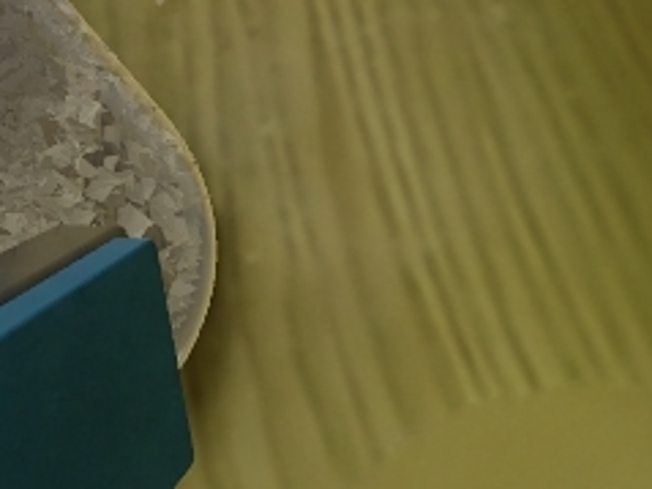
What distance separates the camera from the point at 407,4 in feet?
0.721

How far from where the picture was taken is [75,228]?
87mm

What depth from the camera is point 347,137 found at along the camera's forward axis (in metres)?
0.208

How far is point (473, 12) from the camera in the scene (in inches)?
8.37

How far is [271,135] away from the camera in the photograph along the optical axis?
8.46 inches

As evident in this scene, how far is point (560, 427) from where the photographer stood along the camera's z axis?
16.1 cm

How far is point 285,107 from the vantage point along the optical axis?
0.217 meters
